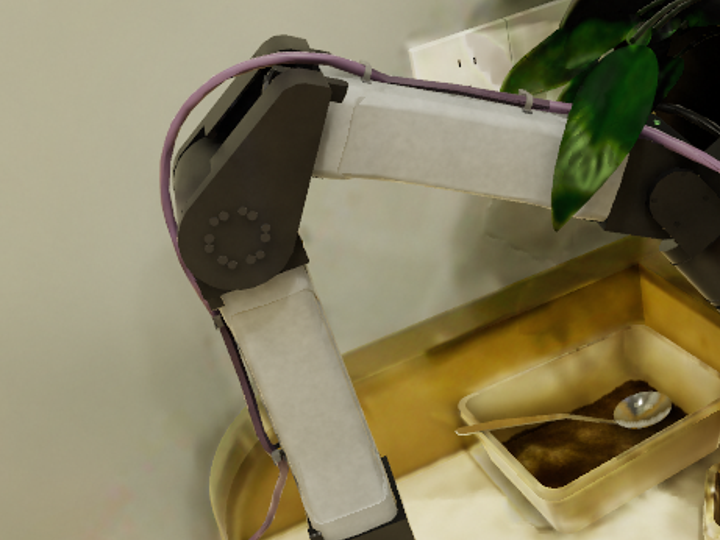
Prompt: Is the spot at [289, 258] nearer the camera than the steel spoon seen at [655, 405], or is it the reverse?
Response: It looks like the spot at [289, 258] is nearer.

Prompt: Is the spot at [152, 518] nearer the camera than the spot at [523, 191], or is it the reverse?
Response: It looks like the spot at [523, 191] is nearer.

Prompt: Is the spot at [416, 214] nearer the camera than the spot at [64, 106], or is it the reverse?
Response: It looks like the spot at [64, 106] is nearer.

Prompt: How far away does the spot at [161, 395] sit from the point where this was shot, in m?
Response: Depth: 0.996m.

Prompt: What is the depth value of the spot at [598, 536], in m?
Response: Somewhere near 0.939m.

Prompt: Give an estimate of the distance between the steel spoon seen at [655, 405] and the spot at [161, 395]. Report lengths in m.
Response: I'd say 0.425m.

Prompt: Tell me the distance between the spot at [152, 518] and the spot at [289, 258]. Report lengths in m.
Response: My estimate is 0.461m.

